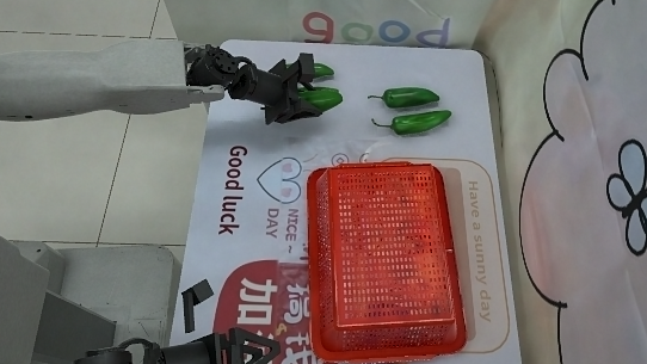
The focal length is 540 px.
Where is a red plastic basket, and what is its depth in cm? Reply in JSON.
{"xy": [451, 340], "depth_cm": 90.3}
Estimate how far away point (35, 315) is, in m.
0.929
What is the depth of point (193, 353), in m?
0.676
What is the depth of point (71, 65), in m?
0.791
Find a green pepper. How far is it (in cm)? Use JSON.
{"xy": [408, 93], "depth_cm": 111.4}
